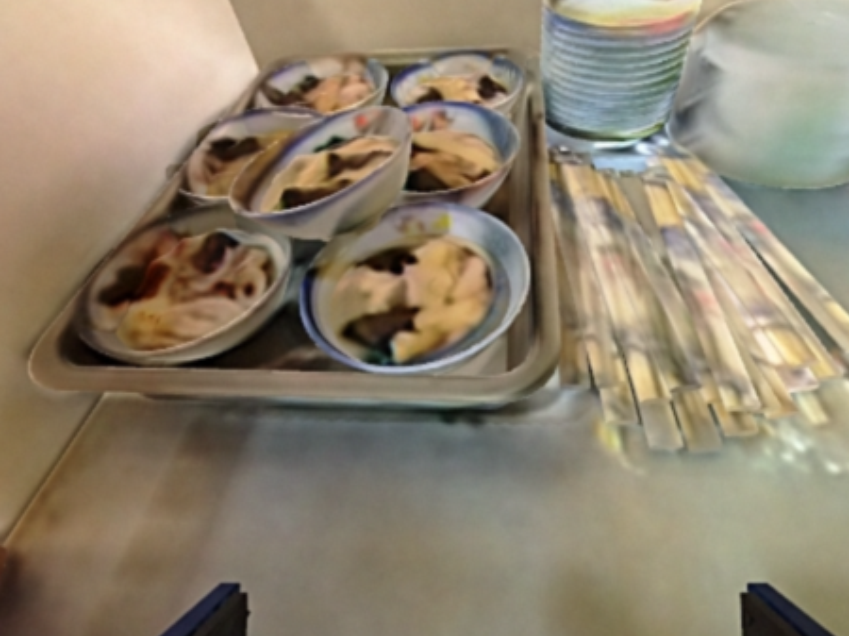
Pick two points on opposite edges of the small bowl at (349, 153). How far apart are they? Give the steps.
Real span ≈ 11.3 cm
Edges: (230, 202), (409, 158)
Apparent span = √((409 - 230)² + (202 - 158)²) = 184 px
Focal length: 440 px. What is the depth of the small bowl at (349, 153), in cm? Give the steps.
Depth = focal length × real span / apparent span = 440 × 11.3 / 184 = 27.0 cm
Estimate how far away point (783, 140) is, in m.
0.341
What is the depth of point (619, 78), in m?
0.352
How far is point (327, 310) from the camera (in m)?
0.262
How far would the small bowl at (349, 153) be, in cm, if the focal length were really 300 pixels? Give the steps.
Depth = focal length × real span / apparent span = 300 × 11.3 / 184 = 18.4 cm
